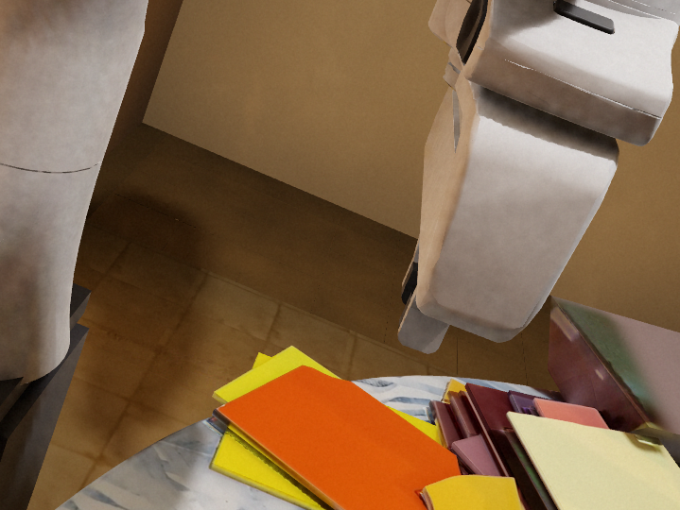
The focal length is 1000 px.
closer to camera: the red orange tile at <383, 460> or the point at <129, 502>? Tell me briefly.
That's the point at <129, 502>.
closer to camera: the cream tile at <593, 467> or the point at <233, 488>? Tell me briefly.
That's the point at <233, 488>.
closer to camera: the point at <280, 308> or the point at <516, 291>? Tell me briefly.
That's the point at <516, 291>.
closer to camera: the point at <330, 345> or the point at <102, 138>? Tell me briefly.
That's the point at <102, 138>.
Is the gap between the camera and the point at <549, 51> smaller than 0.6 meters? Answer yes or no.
Yes
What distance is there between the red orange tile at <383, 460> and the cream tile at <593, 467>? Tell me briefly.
approx 0.154 meters
